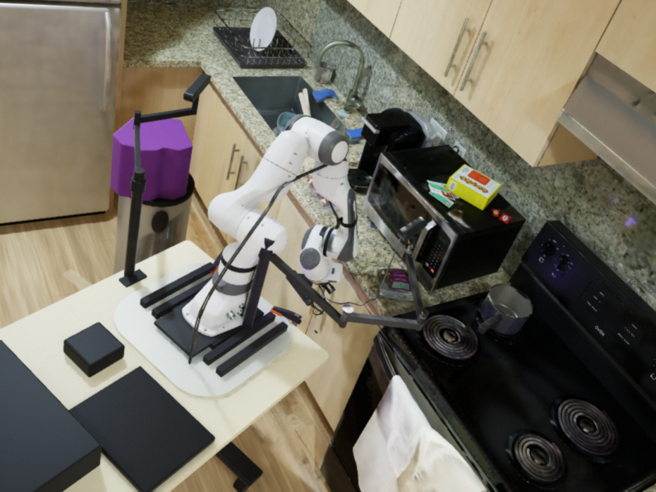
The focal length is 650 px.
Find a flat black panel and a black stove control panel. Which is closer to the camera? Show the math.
Flat black panel: at (136, 419), depth ≈ 171.0 cm
Black stove control panel: at (549, 273), depth ≈ 220.7 cm
Depths: 171.0 < 220.7
Closer to the camera: flat black panel
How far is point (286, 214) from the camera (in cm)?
269.9
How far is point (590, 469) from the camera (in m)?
1.817
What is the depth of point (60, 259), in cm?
309.2
